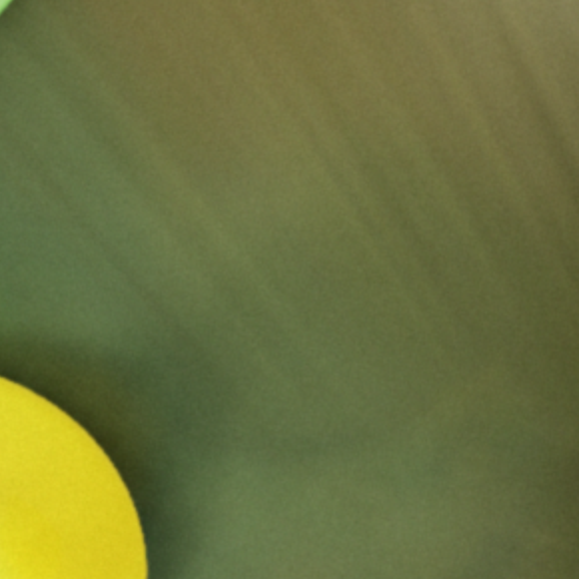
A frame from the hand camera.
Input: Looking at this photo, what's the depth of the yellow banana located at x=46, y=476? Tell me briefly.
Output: 124 mm, roughly.
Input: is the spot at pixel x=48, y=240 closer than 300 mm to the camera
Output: Yes
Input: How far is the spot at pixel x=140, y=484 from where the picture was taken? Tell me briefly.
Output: Maybe 149 mm.
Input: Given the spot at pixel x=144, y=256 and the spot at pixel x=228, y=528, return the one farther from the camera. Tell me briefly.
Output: That would be the spot at pixel x=228, y=528.
